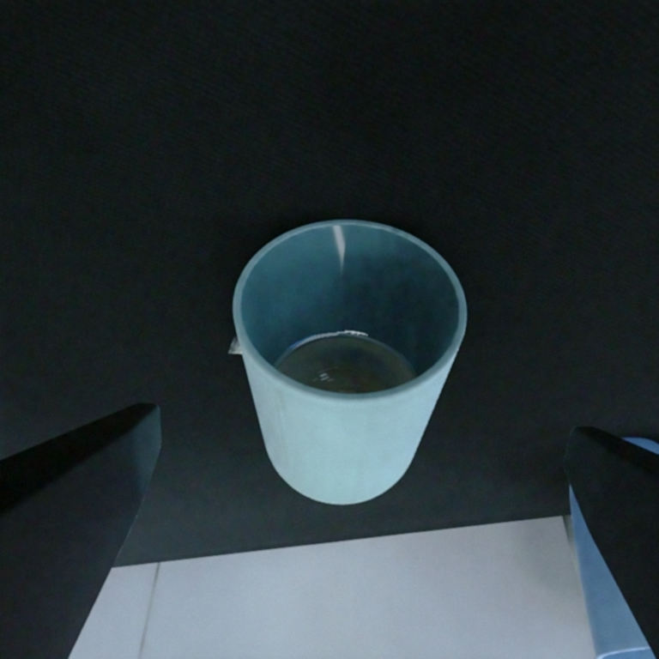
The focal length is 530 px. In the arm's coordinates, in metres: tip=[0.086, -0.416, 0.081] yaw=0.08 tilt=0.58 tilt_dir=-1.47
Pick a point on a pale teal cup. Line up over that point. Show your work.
Pale teal cup: pixel (315, 305)
Where the gripper would land: (358, 171)
Offset right in the picture ≈ -0.011 m
Offset up in the picture ≈ -0.061 m
Picture right, in the arm's axes = (cos(yaw), sin(yaw)) = (cos(0.08), sin(0.08)) = (0.997, 0.080)
Picture up, in the arm's axes = (-sin(yaw), cos(yaw)) = (-0.080, 0.997)
Move = offset right × picture right + offset up × picture up = -0.011 × (0.997, 0.080) + (-0.061) × (-0.080, 0.997) = (-0.006, -0.062) m
New position = tip + move = (0.086, -0.416) + (-0.006, -0.062) = (0.080, -0.478) m
Length of the move = √((-0.006)² + (-0.062)²) = 0.062 m
Lined up before the move (within 0.02 m)? 0.062 ≥ 0.02, so no
